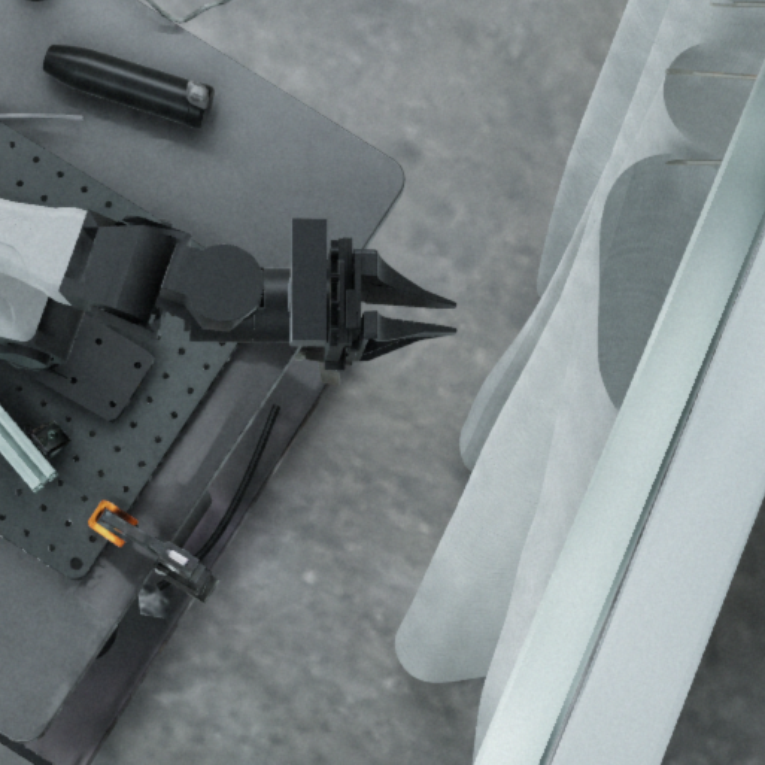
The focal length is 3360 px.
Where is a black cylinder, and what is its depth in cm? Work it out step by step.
Location: (111, 75)
Edges: (44, 55), (209, 109)
Size in the image = sqrt((209 - 44)^2 + (109 - 55)^2) = 174 px
True size ≈ 15.5 cm
Depth = focal length * true size / size in the image = 3360 * 15.5 / 174 = 299.3 cm
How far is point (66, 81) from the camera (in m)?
2.978
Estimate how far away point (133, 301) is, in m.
2.488
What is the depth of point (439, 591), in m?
3.169
